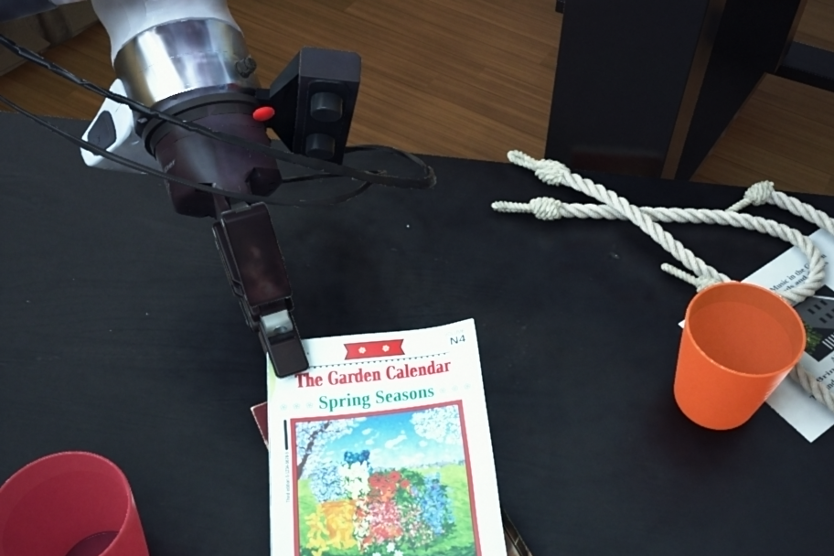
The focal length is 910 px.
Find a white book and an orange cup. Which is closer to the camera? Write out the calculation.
White book: at (359, 486), depth ~ 54.3 cm
Orange cup: at (721, 347), depth ~ 64.5 cm
Compare the depths: 54.3 < 64.5
Closer to the camera: white book
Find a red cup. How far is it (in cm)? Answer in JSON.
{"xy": [65, 521], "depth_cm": 54.8}
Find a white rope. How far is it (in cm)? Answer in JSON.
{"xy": [620, 211], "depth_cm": 72.9}
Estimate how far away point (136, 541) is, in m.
0.512
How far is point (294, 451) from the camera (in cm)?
55.0
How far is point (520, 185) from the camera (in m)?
0.769
